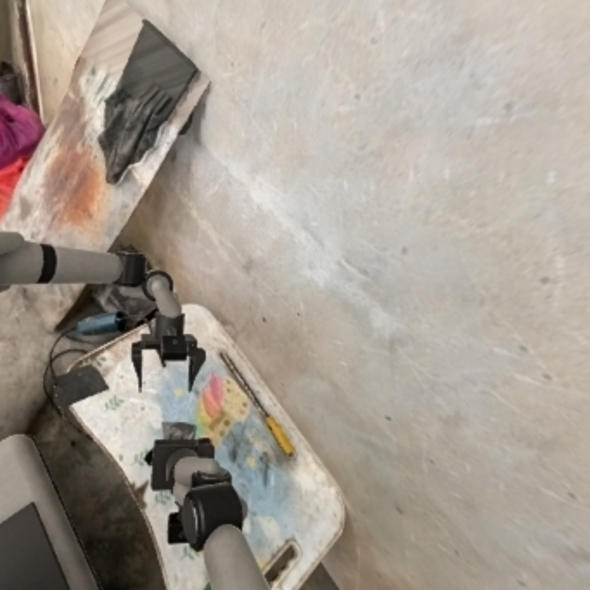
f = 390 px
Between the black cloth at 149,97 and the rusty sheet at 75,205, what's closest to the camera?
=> the black cloth
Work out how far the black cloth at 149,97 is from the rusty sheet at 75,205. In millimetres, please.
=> about 364 millimeters
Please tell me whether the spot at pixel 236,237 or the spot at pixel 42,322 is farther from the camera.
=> the spot at pixel 42,322
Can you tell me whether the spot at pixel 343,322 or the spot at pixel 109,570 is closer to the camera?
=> the spot at pixel 343,322
